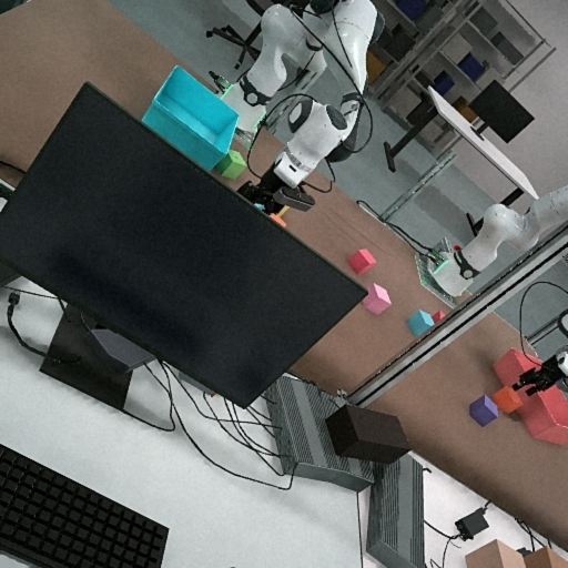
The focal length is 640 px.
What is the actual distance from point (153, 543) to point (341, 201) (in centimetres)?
171.4

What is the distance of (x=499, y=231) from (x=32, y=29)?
1657 millimetres

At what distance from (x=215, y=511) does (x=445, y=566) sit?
24.54 inches

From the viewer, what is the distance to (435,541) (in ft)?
4.717

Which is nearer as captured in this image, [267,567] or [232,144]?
[267,567]

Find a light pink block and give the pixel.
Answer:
(372, 302)

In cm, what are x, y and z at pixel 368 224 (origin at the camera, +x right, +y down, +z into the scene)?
(33.2, -23.2, 248.3)

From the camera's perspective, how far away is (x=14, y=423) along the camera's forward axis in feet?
3.055

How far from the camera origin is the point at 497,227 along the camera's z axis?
2.306 m

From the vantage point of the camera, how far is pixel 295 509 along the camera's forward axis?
120.5 centimetres

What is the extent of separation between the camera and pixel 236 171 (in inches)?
75.12

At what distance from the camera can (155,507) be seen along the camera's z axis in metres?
1.000

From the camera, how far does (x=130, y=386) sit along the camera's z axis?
1.127 metres

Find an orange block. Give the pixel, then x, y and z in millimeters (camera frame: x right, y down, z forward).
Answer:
(511, 397), at (767, 383, 2138)

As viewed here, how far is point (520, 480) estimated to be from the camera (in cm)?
191.5

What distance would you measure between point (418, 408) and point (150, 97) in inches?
47.60

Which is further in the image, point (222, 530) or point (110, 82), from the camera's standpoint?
point (110, 82)

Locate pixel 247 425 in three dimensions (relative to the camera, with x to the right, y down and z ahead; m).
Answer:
(-0.072, 0.282, 1.269)

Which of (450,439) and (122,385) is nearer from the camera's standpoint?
(122,385)
